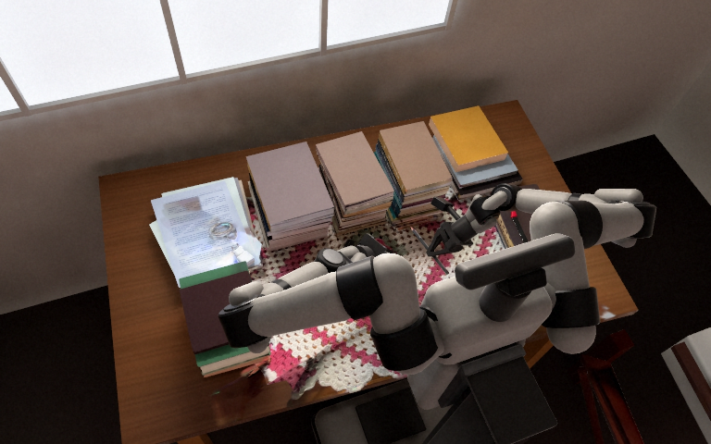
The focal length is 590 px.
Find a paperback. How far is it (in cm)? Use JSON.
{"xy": [357, 160], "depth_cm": 158.8}
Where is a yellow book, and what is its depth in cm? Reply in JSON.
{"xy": [472, 131], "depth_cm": 180.1}
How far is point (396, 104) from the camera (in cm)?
204.4
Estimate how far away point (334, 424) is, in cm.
193.6
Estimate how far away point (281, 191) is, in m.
1.536
